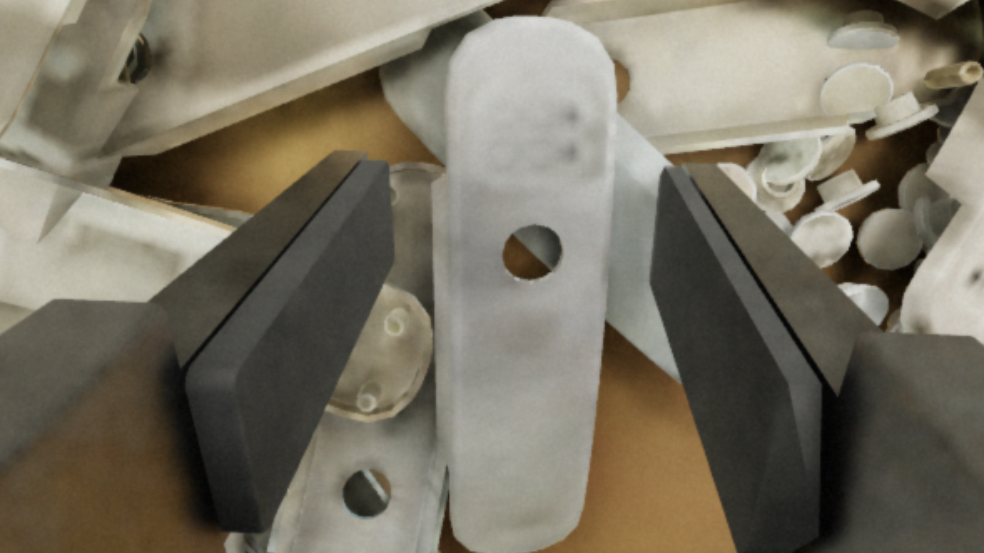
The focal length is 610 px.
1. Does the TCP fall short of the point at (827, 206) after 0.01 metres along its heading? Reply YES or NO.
YES
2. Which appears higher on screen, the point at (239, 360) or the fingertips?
the fingertips
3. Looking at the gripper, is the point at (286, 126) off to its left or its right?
left
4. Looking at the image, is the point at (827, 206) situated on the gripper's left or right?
right
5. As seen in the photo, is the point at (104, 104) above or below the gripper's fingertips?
above
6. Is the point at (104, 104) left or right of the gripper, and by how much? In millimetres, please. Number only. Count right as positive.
-56
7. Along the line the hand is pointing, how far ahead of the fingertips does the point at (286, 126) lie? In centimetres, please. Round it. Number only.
4
